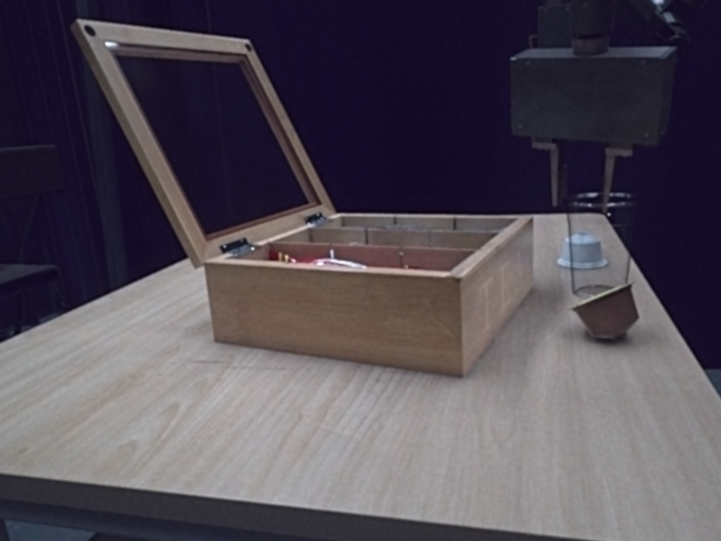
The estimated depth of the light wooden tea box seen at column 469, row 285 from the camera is 16.3 in.
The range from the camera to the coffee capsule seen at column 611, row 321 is 17.4 in.
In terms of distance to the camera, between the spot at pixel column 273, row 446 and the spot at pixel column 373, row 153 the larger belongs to the spot at pixel column 373, row 153.
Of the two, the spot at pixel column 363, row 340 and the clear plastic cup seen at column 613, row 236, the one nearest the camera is the spot at pixel column 363, row 340.
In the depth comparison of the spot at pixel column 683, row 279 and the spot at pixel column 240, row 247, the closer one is the spot at pixel column 240, row 247.
